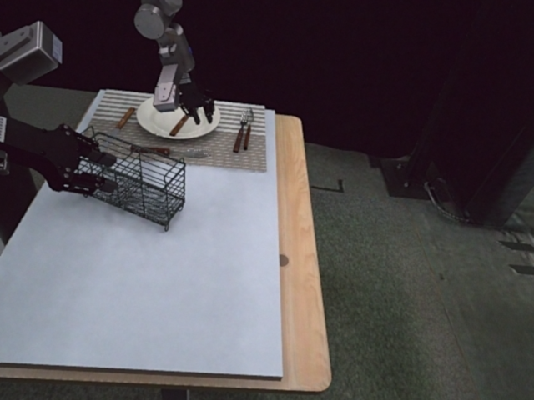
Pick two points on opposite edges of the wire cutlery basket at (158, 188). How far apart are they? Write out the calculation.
Actual size ~ 13.2 cm
Edge pixels: (118, 208), (140, 145)
Size in pixels = sqrt((140 - 118)**2 + (208 - 145)**2) = 67 px
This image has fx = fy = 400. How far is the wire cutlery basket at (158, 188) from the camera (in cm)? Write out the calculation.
Depth = focal length * actual size / size in pixels = 400 * 13.2 / 67 = 78.8 cm
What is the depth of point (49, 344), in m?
0.62
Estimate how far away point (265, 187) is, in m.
0.95
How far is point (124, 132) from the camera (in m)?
1.03
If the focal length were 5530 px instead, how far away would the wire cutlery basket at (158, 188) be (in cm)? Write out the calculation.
Depth = focal length * actual size / size in pixels = 5530 * 13.2 / 67 = 1089.5 cm
